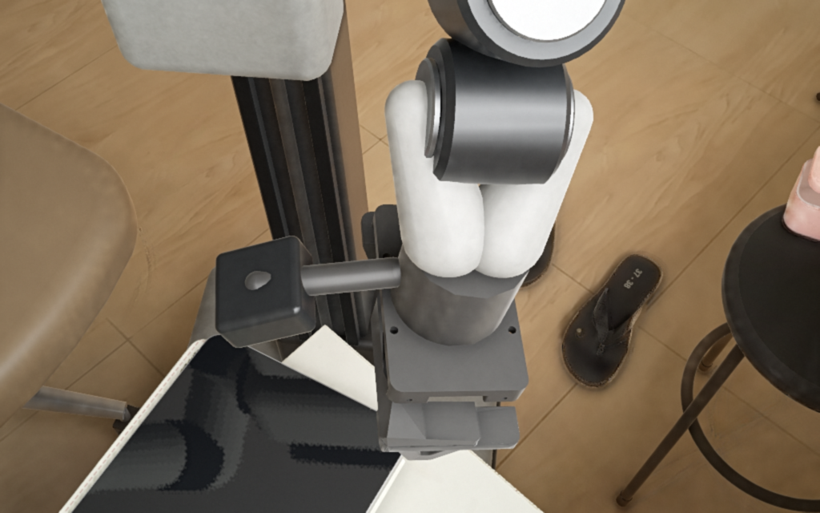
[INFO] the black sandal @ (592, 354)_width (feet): 0.3
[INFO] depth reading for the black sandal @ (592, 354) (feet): 5.2
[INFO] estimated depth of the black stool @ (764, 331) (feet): 3.4
